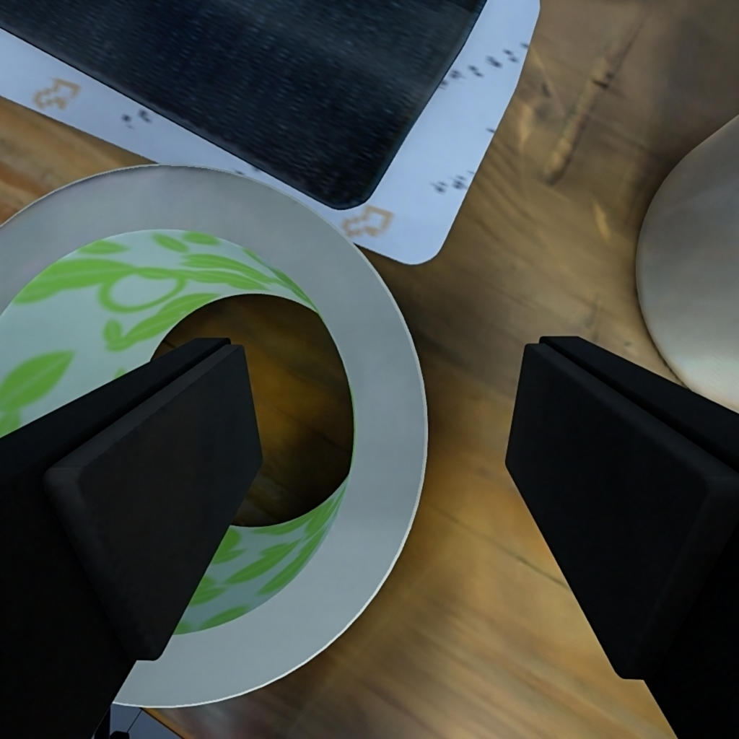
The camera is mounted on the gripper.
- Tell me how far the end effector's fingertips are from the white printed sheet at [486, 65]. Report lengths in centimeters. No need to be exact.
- 12 cm
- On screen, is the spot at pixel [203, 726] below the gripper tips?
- yes
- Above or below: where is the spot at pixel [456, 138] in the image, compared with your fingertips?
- above
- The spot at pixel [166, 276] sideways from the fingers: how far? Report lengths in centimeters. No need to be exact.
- left: 6 cm
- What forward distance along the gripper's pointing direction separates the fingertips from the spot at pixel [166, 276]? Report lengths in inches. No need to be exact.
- 1 in
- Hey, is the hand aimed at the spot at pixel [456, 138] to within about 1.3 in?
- no
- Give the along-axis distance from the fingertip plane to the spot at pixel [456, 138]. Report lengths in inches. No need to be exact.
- 3 in
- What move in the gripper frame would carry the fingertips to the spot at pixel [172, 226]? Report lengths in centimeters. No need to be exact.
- left: 4 cm, then up: 3 cm, then forward: 1 cm
